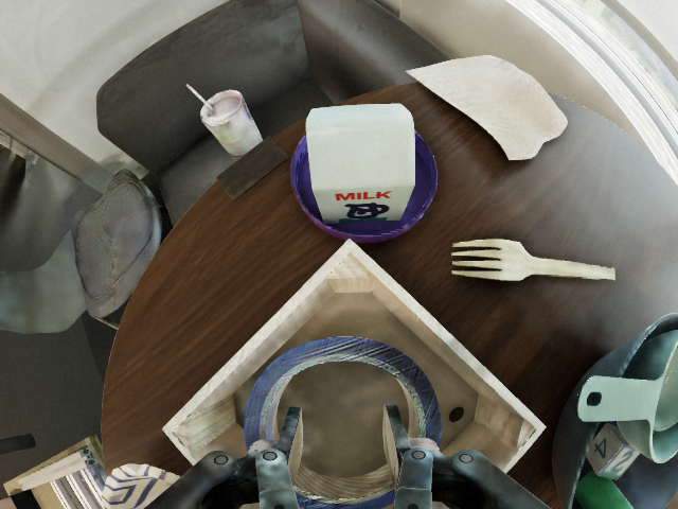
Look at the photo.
The napkin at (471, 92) — how much sideways and how much up or down to line up? Reply in plain English.
Go 0.110 metres to the right and 0.217 metres up.
How far sideways must you move the gripper to be aligned with the fork? Reply in plain English.
0.108 metres to the right, more or less.
How far above or below the gripper's pointing line does the fork sit in the in-hand camera? Reply in plain English.
Go 0.086 metres up.
Need depth of the napkin from the camera. Reply in plain English.
The camera is 0.209 metres from the napkin.
tcp to the fork along the approach axis, how far
Reply in plain English.
0.034 metres or so.
